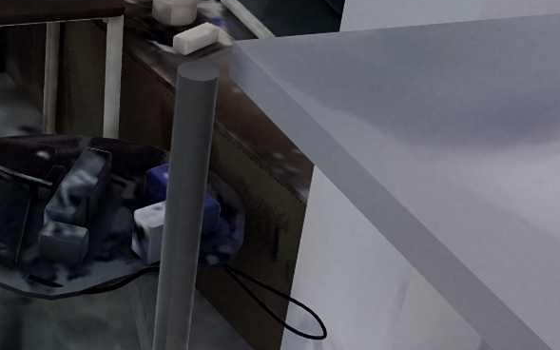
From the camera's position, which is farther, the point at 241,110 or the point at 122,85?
the point at 122,85

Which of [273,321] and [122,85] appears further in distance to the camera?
[122,85]

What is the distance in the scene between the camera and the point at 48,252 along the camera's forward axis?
4.340 ft

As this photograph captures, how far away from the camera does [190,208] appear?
0.809 meters

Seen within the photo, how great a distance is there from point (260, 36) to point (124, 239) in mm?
559

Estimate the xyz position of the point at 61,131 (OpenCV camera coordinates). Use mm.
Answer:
(-445, -88, 2036)

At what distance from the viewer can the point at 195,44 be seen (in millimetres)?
1720

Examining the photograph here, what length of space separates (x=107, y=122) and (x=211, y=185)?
0.274 metres

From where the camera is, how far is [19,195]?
1.403 meters

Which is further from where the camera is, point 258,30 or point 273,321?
point 258,30

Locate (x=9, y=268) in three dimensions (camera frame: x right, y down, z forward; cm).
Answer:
(-35.2, 12.2, 130.4)

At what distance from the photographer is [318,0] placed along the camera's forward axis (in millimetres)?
2000

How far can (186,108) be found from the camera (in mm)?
760

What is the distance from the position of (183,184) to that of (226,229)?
0.655 m

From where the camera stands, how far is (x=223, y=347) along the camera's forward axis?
1.592m

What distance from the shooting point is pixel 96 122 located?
6.163 ft

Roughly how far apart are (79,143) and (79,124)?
14.75 inches
